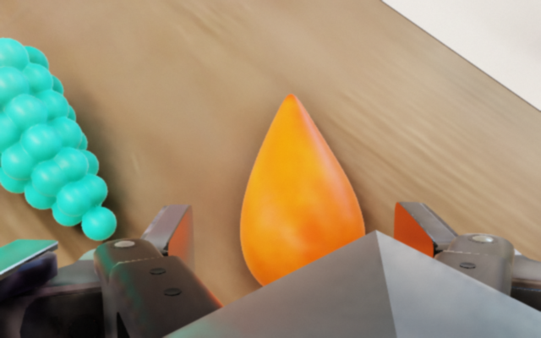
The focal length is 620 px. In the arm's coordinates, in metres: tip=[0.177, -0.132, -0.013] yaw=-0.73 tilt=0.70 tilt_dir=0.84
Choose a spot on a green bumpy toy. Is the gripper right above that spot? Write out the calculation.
Green bumpy toy: at (30, 137)
Going straight down, the gripper lands at: (292, 256)
Error right in the image ≈ -0.082 m
Error up in the image ≈ 0.036 m
Image right, in the arm's axes = (cos(yaw), sin(yaw)) = (cos(-0.73), sin(-0.73)) = (0.745, -0.667)
Image up, in the arm's axes = (-sin(yaw), cos(yaw)) = (0.667, 0.745)
Move = error right · image right + error up · image up = -0.082 · (0.745, -0.667) + 0.036 · (0.667, 0.745) = (-0.037, 0.082) m
Target = tip + move = (0.177, -0.132) + (-0.037, 0.082) = (0.140, -0.050) m
Length of the move = √((-0.037)² + 0.082²) = 0.090 m
Lined up (within 0.02 m)? 0.090 ≥ 0.02, so no
